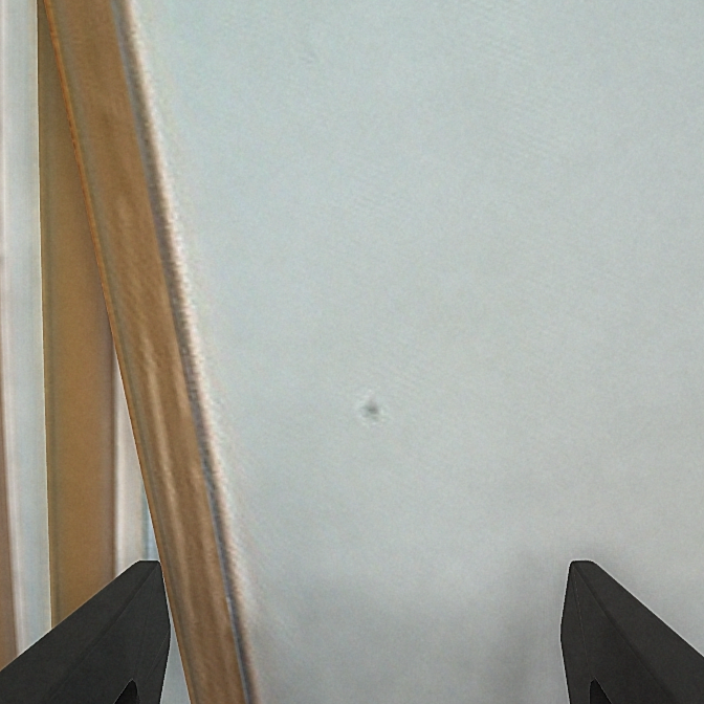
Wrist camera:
**Question:** What's the horizontal offset of the point at 551,546 from the tool tip in this view? Round it. Tell me briefly.
**Answer:** That's 1 inch right.

**Question:** Is the tool tip left of the point at 437,606? Reply YES or NO.
**Answer:** YES

**Question:** Which way should the end effector shift to line up with the point at 110,518, left or right? Tell me briefly.
**Answer:** Pretty sure it's left.

